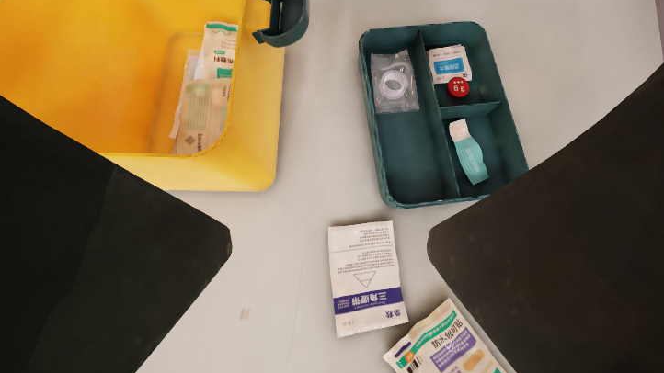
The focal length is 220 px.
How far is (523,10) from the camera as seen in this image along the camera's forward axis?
11.90 inches

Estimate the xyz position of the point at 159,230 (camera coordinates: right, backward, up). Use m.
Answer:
(-0.046, -0.060, -0.012)

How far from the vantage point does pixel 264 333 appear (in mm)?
220

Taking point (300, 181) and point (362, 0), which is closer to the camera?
point (300, 181)

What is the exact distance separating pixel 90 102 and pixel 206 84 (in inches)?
3.71

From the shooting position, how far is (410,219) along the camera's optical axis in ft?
0.796

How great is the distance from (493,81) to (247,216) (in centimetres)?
32.0

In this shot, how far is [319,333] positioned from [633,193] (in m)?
0.244

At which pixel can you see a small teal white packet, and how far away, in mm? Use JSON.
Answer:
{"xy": [472, 151], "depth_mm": 247}

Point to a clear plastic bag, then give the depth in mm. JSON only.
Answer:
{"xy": [404, 94], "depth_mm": 257}

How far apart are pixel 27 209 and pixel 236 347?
0.242 m

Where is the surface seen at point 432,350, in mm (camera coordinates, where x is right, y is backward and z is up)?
(97, -208, -157)

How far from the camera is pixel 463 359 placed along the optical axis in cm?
20.5

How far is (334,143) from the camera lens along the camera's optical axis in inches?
10.27

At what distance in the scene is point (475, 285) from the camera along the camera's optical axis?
0.207 ft

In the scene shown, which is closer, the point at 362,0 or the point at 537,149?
the point at 537,149

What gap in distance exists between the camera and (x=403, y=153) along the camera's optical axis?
25.6 centimetres

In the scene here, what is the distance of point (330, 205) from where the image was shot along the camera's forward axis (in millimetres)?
246

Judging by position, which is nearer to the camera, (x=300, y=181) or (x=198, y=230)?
(x=198, y=230)
